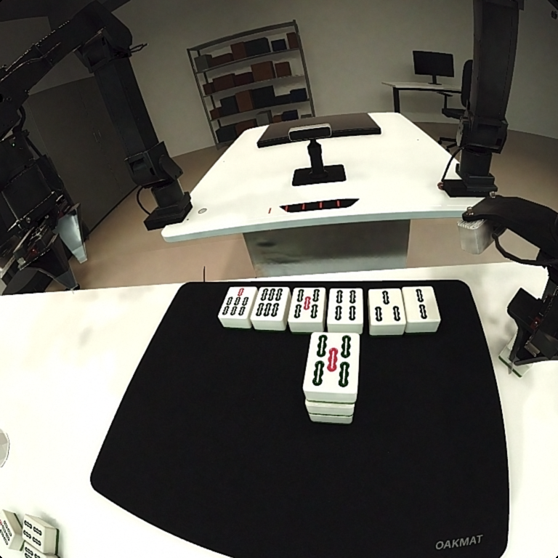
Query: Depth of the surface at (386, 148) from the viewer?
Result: 595 mm
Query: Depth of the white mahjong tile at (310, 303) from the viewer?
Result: 259 mm
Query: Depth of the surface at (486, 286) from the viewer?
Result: 251 mm
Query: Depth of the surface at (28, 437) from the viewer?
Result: 204 mm
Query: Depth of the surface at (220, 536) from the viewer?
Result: 133 mm
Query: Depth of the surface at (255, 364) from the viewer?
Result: 246 mm
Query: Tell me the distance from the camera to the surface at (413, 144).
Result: 598 mm
